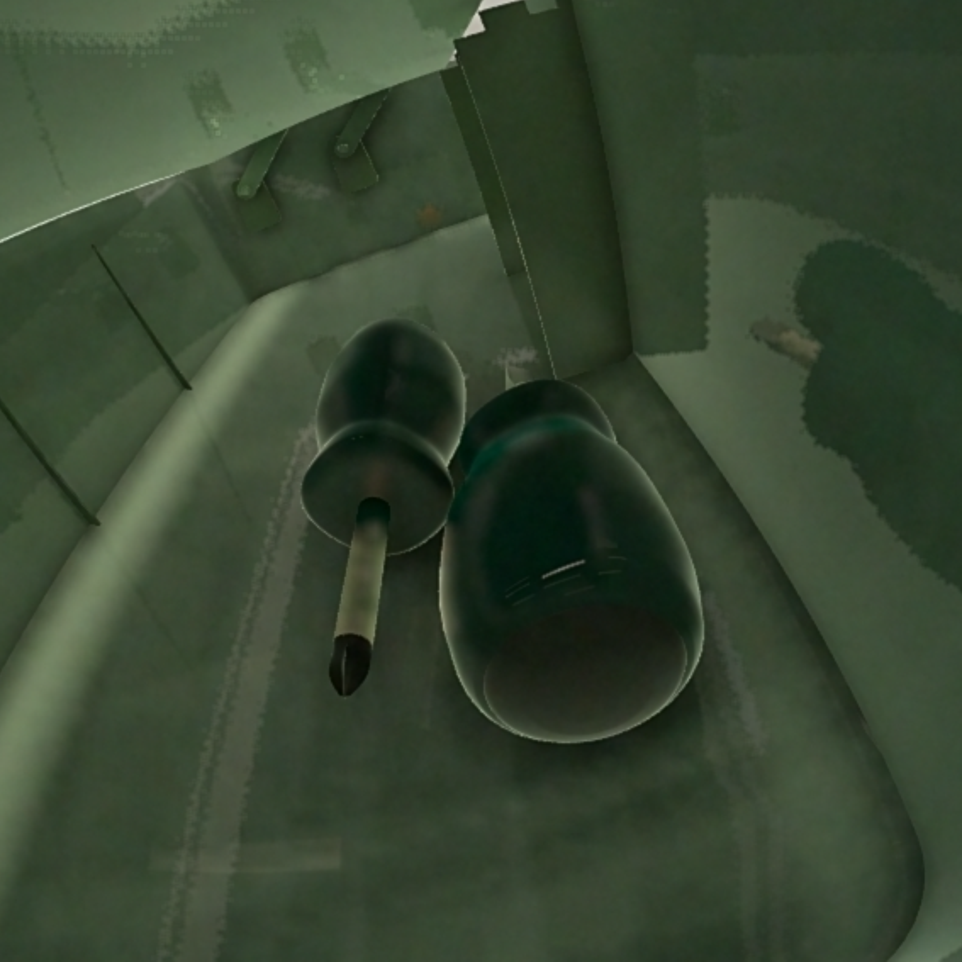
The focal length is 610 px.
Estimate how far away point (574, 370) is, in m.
0.158
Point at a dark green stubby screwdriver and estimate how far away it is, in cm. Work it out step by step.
Position in the image: (543, 489)
Endpoints: (439, 590), (669, 513)
Size in the image = √((669 - 439)² + (590 - 513)²) = 243 px
Actual size ≈ 2.8 cm
Distance = focal length × actual size / size in the image = 610 × 2.8 / 243 = 7.0 cm
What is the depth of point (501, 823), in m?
0.070
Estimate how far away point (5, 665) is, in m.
0.140
